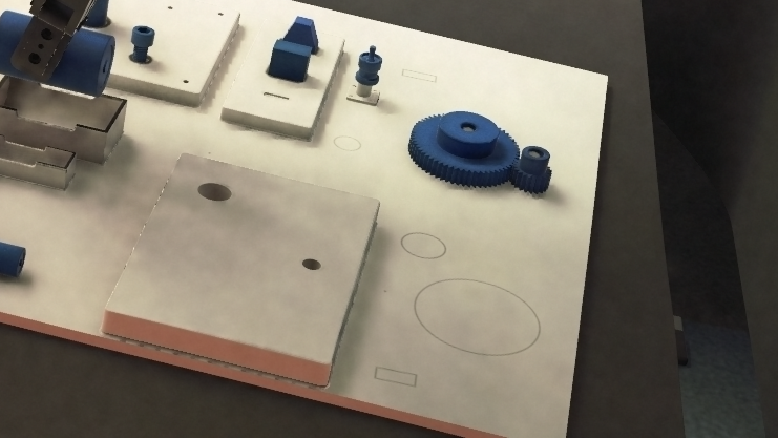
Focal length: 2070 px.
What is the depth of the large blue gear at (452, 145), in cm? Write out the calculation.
Actual span ≈ 6.0 cm
Endpoints: (410, 134), (515, 162)
Apparent span = √((515 - 410)² + (162 - 134)²) = 109 px
Distance from the camera = focal length · actual span / apparent span = 2070 · 6.0 / 109 = 113.9 cm
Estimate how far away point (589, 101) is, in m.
1.24
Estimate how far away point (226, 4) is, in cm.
126.3
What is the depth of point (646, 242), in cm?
112.4
